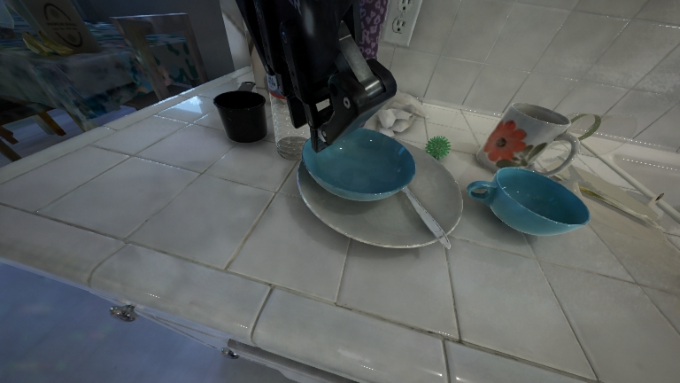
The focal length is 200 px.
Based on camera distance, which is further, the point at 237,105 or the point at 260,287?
the point at 237,105

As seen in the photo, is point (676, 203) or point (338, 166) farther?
point (676, 203)

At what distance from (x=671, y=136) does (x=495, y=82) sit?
1.523ft

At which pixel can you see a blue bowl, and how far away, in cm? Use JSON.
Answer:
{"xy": [370, 170], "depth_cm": 29.9}

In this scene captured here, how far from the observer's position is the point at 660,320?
20.5 centimetres

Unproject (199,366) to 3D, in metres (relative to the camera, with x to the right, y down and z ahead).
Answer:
(-0.561, 0.699, 0.801)

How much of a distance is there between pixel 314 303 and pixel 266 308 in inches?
1.64

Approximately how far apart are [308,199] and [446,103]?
55.4cm

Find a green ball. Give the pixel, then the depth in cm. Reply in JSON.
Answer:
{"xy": [437, 143], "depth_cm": 35.2}

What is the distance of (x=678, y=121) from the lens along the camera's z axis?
1.601 ft

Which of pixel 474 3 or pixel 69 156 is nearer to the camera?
pixel 69 156

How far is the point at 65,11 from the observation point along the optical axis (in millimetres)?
955

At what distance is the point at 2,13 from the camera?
0.97 metres

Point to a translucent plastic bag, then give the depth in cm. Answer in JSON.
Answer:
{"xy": [639, 206], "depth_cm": 33.8}

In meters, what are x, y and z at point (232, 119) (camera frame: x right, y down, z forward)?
(-0.165, -0.110, 0.307)

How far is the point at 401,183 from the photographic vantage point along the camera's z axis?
25.3 centimetres

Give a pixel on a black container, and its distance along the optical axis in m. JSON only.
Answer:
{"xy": [235, 116], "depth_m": 0.304}

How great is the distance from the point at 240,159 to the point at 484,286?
0.36 m

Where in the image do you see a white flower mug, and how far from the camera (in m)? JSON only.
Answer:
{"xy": [521, 144], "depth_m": 0.320}

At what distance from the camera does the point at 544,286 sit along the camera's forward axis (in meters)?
0.22

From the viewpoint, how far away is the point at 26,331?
0.82 m

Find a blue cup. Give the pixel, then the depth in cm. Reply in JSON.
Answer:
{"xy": [506, 194], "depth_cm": 24.0}

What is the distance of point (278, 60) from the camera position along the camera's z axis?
134mm
